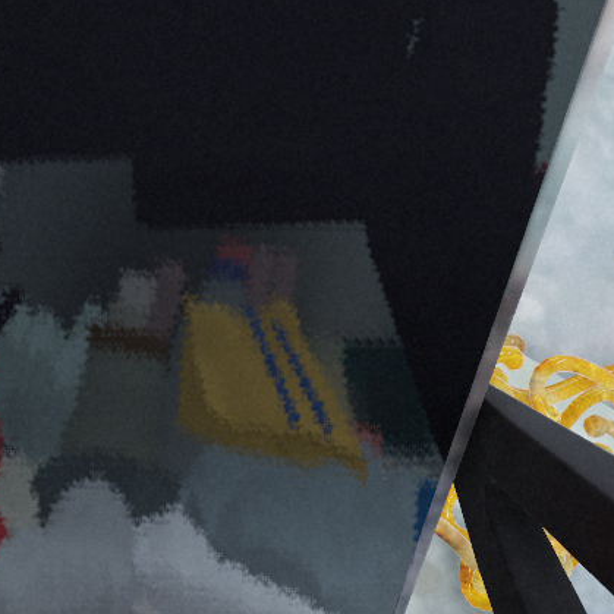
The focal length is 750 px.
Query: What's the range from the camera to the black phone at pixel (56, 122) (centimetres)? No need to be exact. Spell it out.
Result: seven centimetres
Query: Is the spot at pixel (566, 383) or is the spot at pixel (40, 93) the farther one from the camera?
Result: the spot at pixel (566, 383)
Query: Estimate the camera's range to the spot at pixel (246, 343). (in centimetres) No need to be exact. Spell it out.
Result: nine centimetres
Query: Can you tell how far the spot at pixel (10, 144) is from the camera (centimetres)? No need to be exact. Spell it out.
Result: seven centimetres
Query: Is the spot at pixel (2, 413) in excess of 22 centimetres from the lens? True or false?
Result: false
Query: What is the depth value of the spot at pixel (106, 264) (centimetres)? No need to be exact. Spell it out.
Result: eight centimetres
